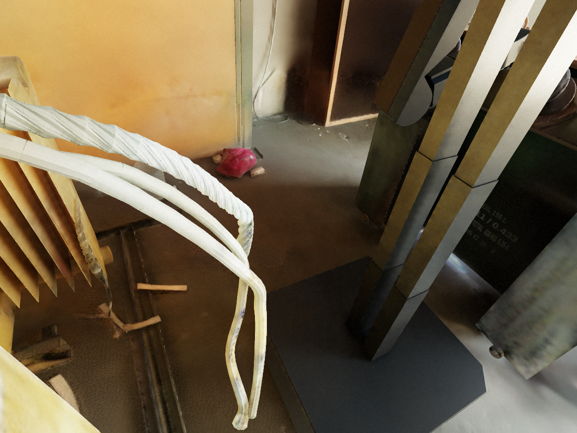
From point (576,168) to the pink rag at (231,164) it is 70 inches.
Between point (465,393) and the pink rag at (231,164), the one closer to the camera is point (465,393).
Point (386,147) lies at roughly 57 inches from the camera.
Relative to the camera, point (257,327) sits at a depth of 14 inches.
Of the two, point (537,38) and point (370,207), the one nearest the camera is point (537,38).
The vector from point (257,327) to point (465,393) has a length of 37 inches.
